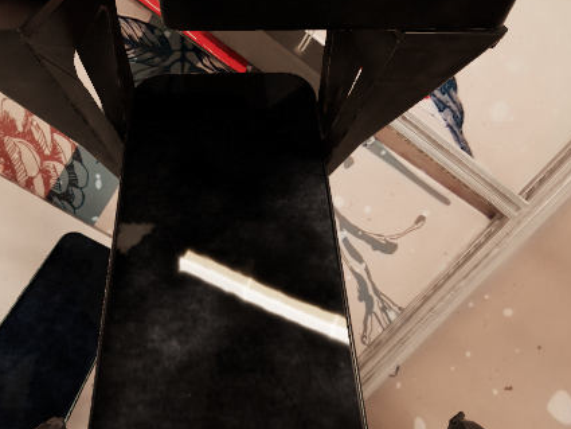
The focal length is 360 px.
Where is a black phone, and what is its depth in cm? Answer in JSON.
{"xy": [186, 412], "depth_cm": 9.3}
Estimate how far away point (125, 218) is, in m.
0.116
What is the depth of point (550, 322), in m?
0.479
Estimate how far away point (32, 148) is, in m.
0.566
